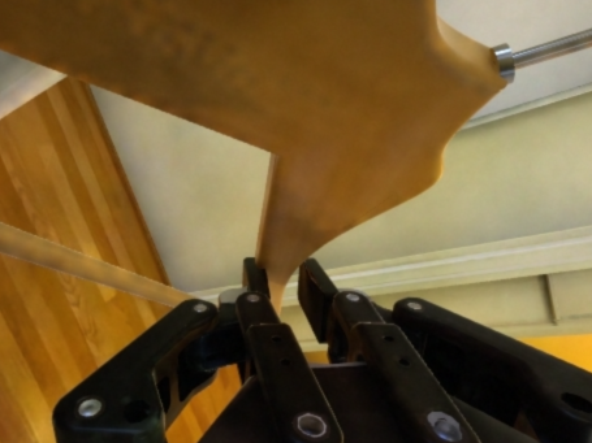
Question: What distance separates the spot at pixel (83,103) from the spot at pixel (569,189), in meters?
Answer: 1.354

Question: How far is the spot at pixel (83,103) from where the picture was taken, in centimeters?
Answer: 109.7

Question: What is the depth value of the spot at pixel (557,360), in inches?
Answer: 4.3

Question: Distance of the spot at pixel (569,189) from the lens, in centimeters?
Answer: 99.2

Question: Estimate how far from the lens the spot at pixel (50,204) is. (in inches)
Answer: 34.8

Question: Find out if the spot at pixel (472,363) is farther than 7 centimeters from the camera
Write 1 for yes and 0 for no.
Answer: 1

